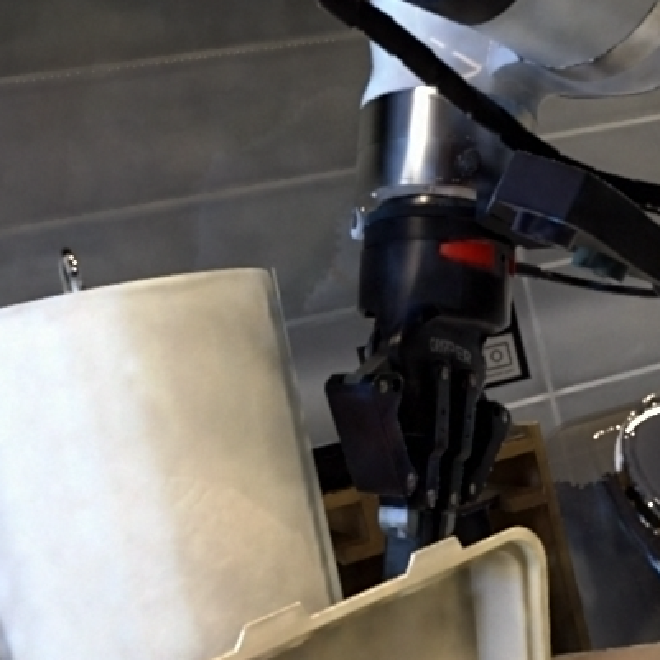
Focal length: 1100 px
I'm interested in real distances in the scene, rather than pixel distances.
* **the spot at (x=405, y=364) to the spot at (x=586, y=27) dist:** 0.162 m
* **the spot at (x=377, y=58) depth estimate:** 0.540 m
* **the spot at (x=344, y=422) depth value:** 0.484 m
* **nearest pick (the spot at (x=405, y=364), the spot at (x=553, y=278)):** the spot at (x=405, y=364)
* **the spot at (x=158, y=649) vs the spot at (x=463, y=56) farther:** the spot at (x=463, y=56)
